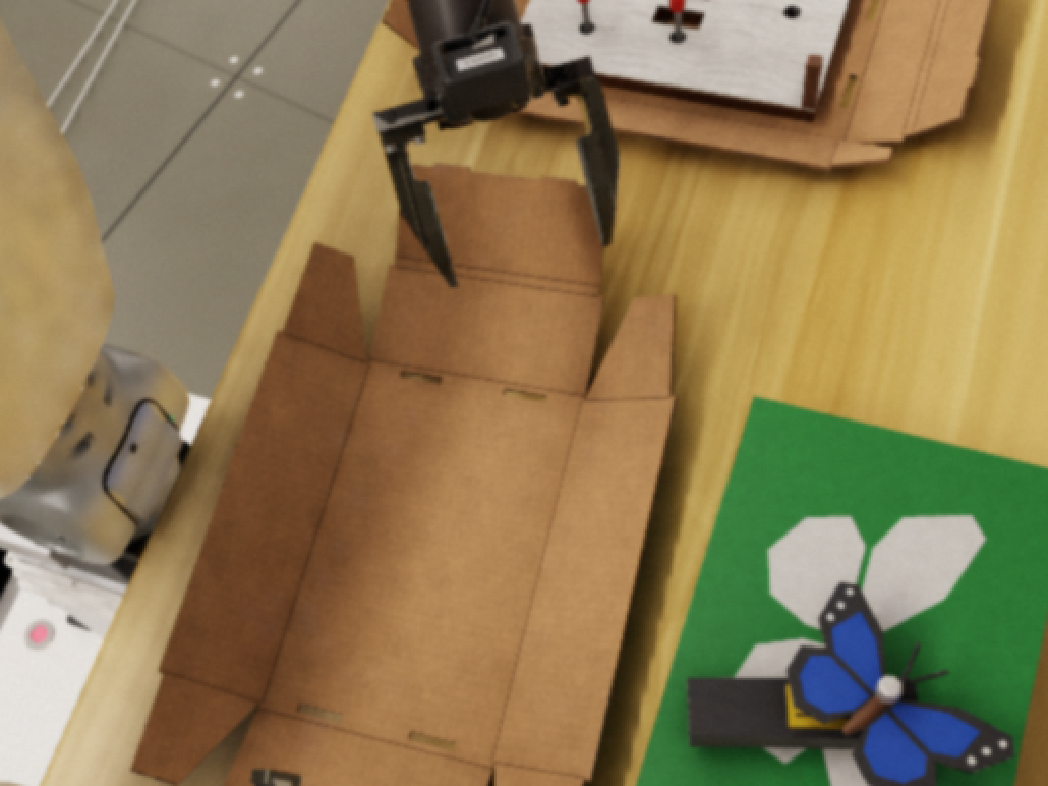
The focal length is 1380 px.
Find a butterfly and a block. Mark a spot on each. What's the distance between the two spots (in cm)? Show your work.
Butterfly: pixel (943, 736), depth ≈ 56.4 cm
Block: pixel (751, 711), depth ≈ 60.1 cm
Gap in the image plane ≈ 6.9 cm
Depth gap = 60.1 − 56.4 = 3.7 cm
Distance = √(gap in the image plane² + depth gap²) = √(6.9² + 3.7²) = 7.8 cm
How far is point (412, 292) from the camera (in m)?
0.808
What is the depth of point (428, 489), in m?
0.766
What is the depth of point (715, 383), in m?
0.763
